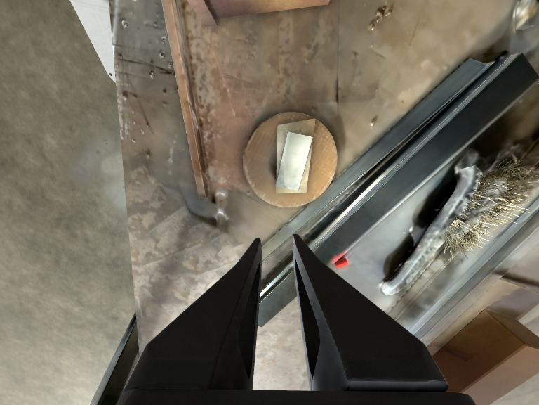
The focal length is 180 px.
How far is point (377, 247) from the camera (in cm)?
34.2
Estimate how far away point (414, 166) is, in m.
0.254
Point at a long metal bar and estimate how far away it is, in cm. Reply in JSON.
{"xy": [434, 328], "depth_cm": 38.8}
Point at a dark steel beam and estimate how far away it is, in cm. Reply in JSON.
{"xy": [493, 88], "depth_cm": 21.9}
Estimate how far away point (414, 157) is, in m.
0.250
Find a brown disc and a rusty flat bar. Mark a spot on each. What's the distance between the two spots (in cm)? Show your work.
Brown disc: at (261, 150), depth ≈ 27.4 cm
Rusty flat bar: at (168, 8), depth ≈ 21.8 cm
Gap across the image ≈ 18.7 cm
Depth gap = 27.4 - 21.8 = 5.6 cm
Total distance = √(gap across the image² + depth gap²) = √(18.7² + 5.6²) = 19.5 cm
